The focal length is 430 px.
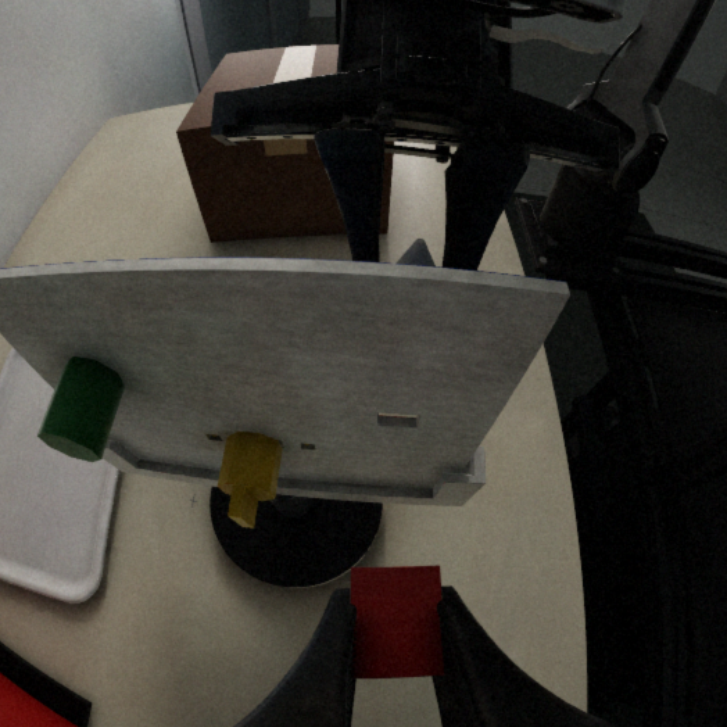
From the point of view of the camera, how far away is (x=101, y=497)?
1.013 ft

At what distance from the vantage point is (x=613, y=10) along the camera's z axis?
0.223 feet

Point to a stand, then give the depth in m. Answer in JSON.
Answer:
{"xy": [290, 530], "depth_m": 0.291}

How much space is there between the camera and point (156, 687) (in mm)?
236

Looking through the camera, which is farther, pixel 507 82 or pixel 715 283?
pixel 715 283

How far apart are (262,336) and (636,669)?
768mm

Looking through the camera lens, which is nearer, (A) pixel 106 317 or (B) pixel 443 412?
(A) pixel 106 317

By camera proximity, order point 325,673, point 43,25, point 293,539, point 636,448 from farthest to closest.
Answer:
point 43,25, point 636,448, point 293,539, point 325,673

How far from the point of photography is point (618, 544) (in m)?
0.587

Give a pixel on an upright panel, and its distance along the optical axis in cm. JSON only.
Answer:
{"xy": [350, 362], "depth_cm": 13.4}

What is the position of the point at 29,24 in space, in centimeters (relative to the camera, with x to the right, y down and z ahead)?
(-51.7, -53.5, 37.8)

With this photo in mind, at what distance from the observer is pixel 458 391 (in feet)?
0.475

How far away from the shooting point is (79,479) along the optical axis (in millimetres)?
317

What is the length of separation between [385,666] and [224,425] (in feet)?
0.411

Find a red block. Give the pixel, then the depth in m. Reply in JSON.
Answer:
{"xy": [396, 623], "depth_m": 0.096}

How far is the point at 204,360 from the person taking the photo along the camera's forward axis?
13.9 centimetres

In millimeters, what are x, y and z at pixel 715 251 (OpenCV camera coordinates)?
(524, -172, 481)

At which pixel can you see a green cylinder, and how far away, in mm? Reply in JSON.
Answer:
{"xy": [86, 393], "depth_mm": 137}

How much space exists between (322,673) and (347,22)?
0.195 metres

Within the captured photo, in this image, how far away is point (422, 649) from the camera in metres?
0.092

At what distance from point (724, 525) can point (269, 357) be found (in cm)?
46.2
